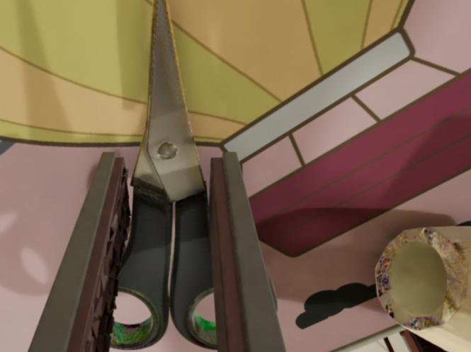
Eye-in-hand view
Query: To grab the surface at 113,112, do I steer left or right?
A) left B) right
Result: A
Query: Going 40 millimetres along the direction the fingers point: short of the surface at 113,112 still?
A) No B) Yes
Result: A
